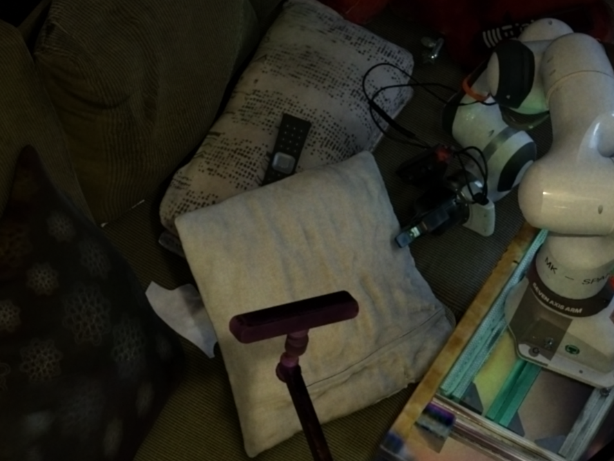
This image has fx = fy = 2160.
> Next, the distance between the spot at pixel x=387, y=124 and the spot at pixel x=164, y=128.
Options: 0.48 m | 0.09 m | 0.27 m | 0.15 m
0.48 m
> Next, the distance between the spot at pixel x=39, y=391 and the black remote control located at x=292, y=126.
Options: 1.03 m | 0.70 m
0.70 m
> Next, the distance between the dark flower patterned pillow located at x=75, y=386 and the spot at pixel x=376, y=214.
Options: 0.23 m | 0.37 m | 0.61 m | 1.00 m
0.61 m
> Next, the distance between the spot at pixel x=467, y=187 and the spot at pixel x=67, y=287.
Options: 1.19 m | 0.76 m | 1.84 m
0.76 m
